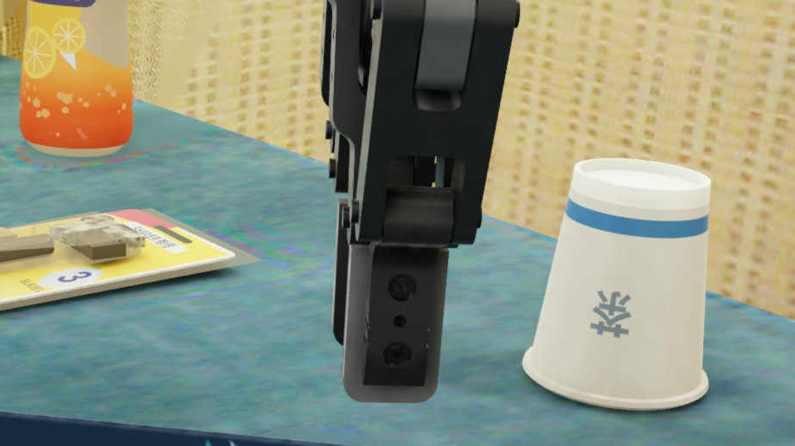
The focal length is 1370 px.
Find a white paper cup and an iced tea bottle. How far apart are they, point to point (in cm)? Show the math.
White paper cup: pixel (586, 347), depth ≈ 51.2 cm
Iced tea bottle: pixel (63, 121), depth ≈ 80.8 cm
Difference across the image ≈ 30.5 cm
Depth difference = 80.8 − 51.2 = 29.6 cm
Total distance = √(difference across the image² + depth difference²) = √(30.5² + 29.6²) = 42.5 cm
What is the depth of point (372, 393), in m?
0.32
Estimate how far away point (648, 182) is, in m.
0.52
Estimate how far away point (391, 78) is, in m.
0.25
